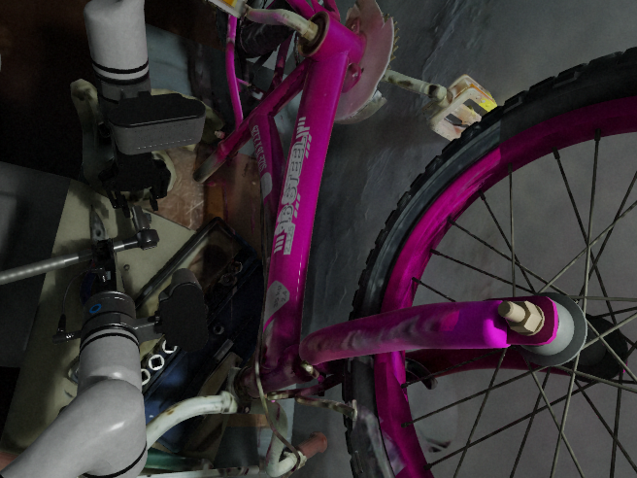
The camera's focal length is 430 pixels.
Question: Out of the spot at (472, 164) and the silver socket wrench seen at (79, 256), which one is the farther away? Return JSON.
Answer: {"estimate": "silver socket wrench seen at (79, 256)"}

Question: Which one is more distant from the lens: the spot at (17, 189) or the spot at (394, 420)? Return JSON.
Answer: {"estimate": "spot at (17, 189)"}

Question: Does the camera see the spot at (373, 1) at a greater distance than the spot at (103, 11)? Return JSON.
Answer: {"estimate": true}

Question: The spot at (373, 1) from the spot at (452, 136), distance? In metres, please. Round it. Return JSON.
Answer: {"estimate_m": 0.20}

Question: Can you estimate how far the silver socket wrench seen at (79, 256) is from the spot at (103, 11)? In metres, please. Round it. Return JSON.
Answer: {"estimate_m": 0.33}

